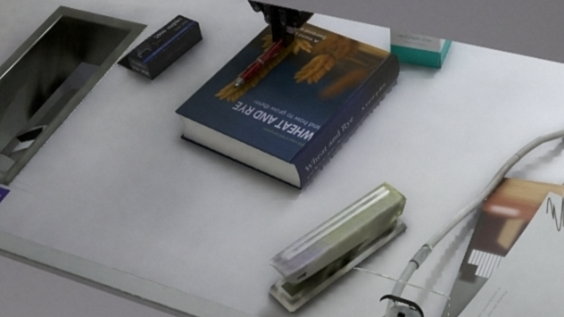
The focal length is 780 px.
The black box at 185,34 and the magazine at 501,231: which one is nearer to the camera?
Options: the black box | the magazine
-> the magazine
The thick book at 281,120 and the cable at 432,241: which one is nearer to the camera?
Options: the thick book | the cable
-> the cable
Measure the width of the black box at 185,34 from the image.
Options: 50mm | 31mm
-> 50mm
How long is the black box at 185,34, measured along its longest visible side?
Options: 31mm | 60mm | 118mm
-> 118mm
